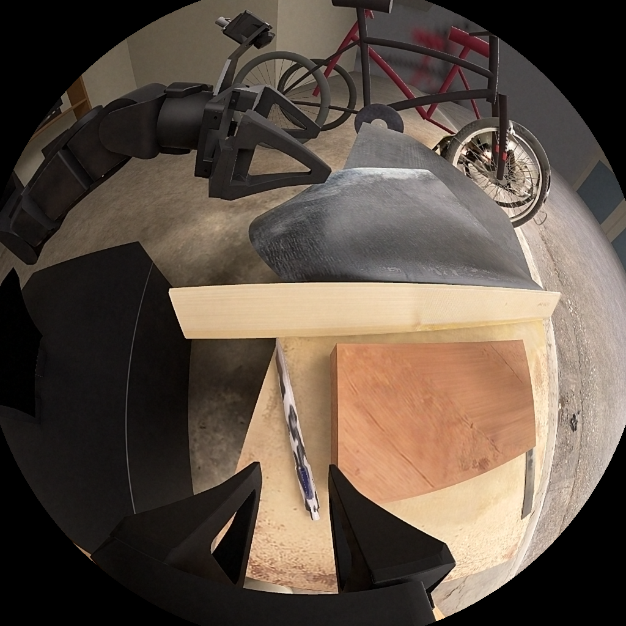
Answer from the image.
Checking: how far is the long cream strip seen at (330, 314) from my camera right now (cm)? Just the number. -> 16.6
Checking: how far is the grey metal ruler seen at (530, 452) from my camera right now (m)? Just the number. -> 0.134
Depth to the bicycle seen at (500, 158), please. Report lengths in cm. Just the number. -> 51.5
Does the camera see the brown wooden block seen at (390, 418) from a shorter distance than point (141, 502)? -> yes
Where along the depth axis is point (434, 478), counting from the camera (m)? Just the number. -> 0.109
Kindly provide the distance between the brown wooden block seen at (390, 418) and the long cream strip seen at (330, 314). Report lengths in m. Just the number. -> 0.084
